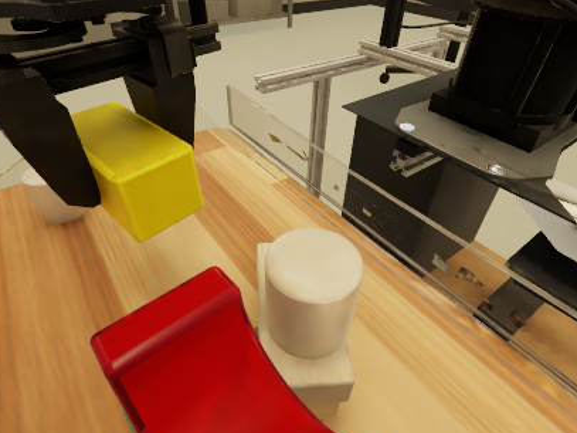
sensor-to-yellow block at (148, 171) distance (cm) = 11.1
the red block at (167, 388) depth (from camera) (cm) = 7.1
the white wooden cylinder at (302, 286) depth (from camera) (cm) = 9.3
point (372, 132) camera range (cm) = 52.6
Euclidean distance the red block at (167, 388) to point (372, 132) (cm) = 50.6
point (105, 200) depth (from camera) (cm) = 12.6
